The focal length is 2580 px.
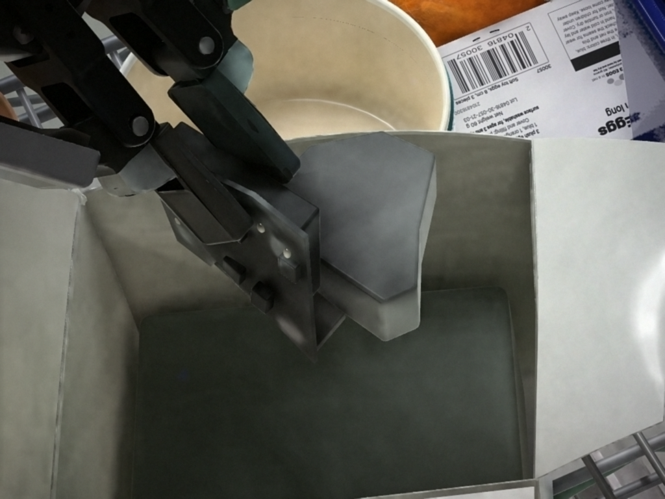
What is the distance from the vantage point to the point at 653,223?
761mm

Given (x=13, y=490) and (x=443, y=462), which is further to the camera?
(x=443, y=462)

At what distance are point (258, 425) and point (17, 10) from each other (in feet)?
0.678

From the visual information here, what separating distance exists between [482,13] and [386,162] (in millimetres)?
233

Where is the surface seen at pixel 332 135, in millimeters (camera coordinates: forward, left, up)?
(808, 0, 36)

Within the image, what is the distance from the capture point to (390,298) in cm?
71.7

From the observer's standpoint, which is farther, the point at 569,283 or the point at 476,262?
the point at 476,262

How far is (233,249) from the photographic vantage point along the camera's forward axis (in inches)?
28.47

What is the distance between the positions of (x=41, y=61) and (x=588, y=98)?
1.097ft

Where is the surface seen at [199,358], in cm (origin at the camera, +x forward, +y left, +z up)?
(84.1, 4.3, -3.6)

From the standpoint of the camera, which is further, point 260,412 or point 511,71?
point 511,71

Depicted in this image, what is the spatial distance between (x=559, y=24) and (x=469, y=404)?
0.684 ft

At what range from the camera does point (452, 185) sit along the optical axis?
2.699 feet

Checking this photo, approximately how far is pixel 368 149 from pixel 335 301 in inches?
1.86

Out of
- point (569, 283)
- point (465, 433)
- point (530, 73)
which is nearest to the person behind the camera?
point (569, 283)

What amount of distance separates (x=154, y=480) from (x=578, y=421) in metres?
0.155

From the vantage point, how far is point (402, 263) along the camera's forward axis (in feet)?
2.375

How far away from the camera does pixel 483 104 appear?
3.156 ft

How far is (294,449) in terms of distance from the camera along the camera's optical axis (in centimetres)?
81.7

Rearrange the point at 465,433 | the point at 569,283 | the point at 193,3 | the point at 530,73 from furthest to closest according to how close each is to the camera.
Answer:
the point at 530,73
the point at 465,433
the point at 569,283
the point at 193,3

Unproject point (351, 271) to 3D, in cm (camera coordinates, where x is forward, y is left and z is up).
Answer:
(72.4, -0.5, -0.6)

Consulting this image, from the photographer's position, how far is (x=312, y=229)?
70.4 cm

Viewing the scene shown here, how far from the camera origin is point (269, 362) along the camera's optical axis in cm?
83.7
